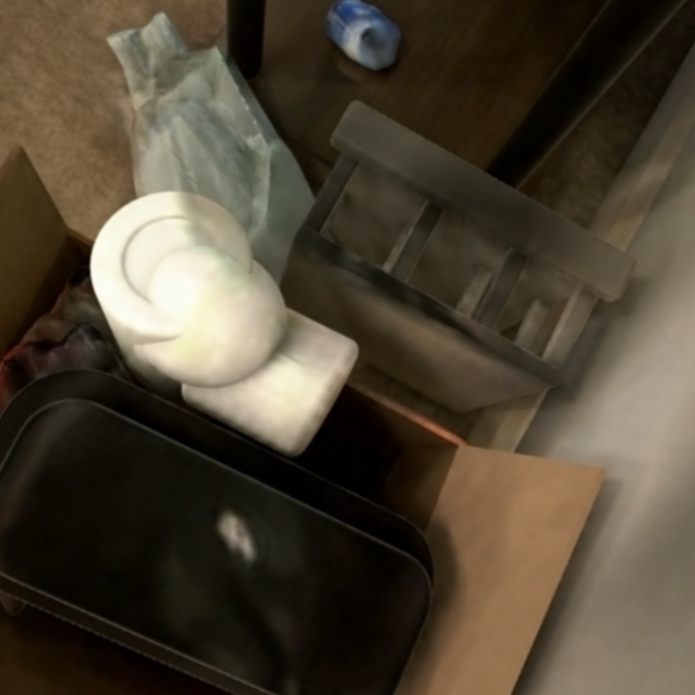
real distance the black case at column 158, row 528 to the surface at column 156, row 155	34 cm
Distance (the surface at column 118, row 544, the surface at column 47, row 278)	19 cm
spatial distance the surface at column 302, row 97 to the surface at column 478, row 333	29 cm
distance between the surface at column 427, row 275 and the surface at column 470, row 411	12 cm
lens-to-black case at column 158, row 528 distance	31 cm
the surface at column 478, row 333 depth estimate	45 cm
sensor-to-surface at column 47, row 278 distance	43 cm
